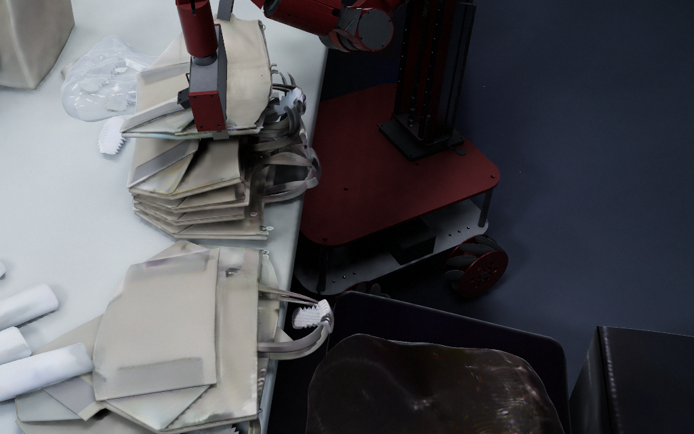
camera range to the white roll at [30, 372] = 122 centimeters
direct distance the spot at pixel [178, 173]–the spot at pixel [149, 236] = 15 centimeters
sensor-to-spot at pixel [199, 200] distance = 146 centimeters
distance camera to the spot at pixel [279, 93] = 186 centimeters
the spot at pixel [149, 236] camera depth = 152 centimeters
